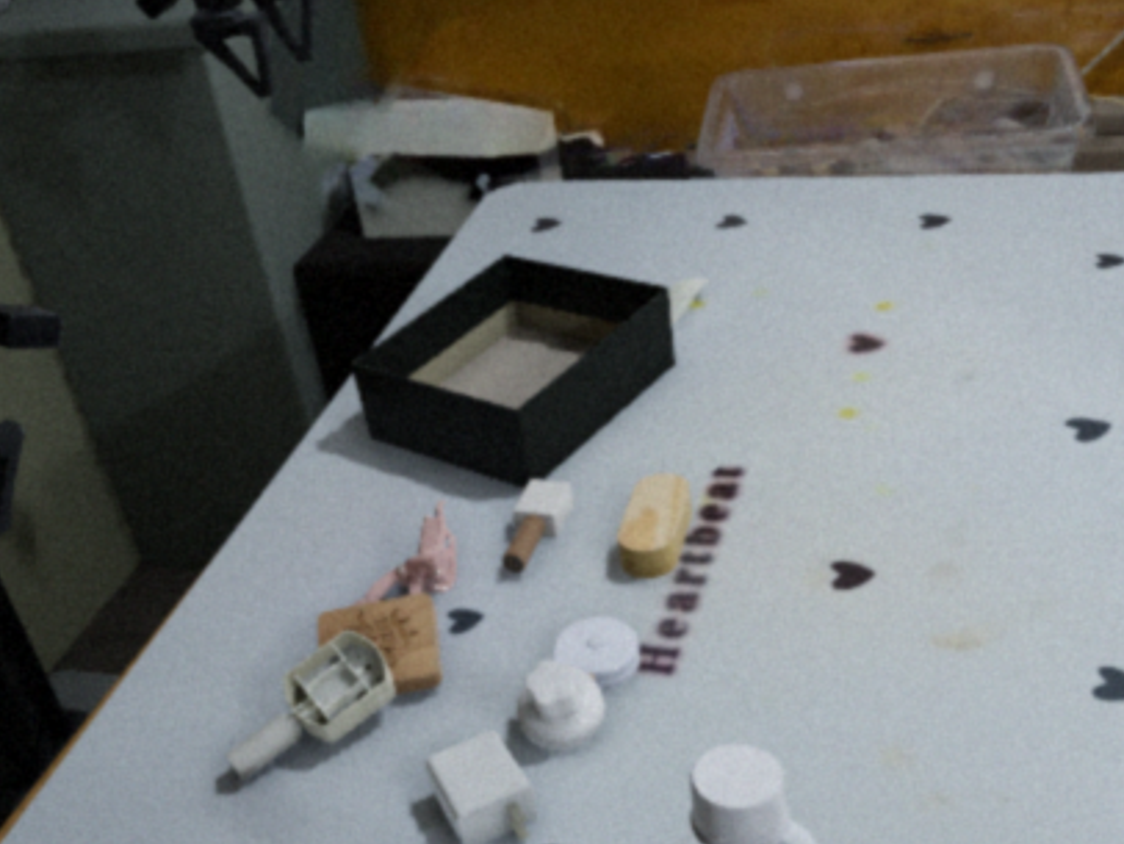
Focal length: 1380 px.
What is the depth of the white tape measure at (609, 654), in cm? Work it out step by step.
Actual size ≈ 5.1 cm
Edge pixels: (566, 628), (636, 671)
Apparent size = sqrt((636 - 566)^2 + (671 - 628)^2) = 82 px
Depth = focal length * actual size / apparent size = 1380 * 5.1 / 82 = 85.8 cm
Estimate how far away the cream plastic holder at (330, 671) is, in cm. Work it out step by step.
Actual size ≈ 10.8 cm
Edge pixels: (232, 764), (381, 654)
Apparent size = sqrt((381 - 232)^2 + (764 - 654)^2) = 185 px
Depth = focal length * actual size / apparent size = 1380 * 10.8 / 185 = 80.6 cm
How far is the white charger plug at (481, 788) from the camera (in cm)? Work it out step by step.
Actual size ≈ 5.4 cm
Edge pixels: (459, 744), (503, 832)
Apparent size = sqrt((503 - 459)^2 + (832 - 744)^2) = 98 px
Depth = focal length * actual size / apparent size = 1380 * 5.4 / 98 = 76.0 cm
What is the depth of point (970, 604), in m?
0.823
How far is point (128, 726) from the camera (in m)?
0.863
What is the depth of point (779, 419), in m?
1.016
